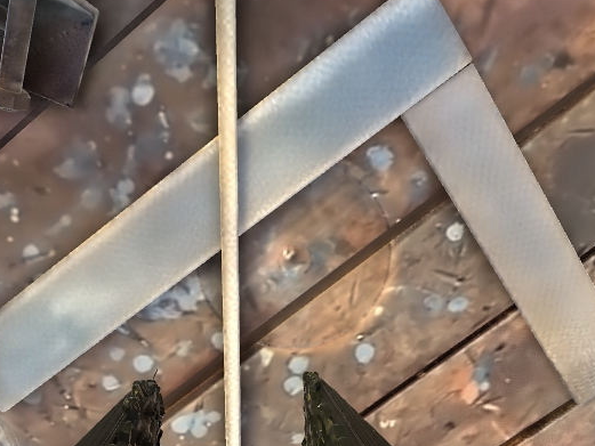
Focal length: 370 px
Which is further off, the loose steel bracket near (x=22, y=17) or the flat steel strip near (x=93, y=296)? the flat steel strip
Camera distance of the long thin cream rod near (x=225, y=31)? 148 mm
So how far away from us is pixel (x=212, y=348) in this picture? 185 mm
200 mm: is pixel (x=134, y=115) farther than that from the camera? no
